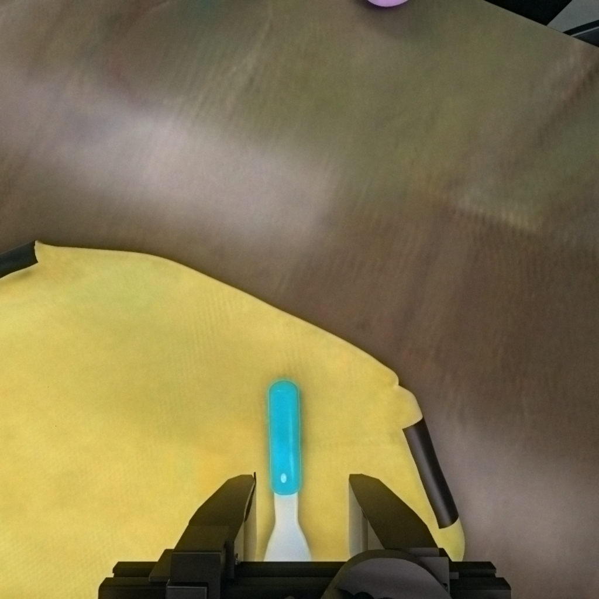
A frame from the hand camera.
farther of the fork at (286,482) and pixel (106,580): the fork at (286,482)
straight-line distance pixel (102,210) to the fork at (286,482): 16 centimeters
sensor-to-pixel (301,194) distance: 19 centimeters
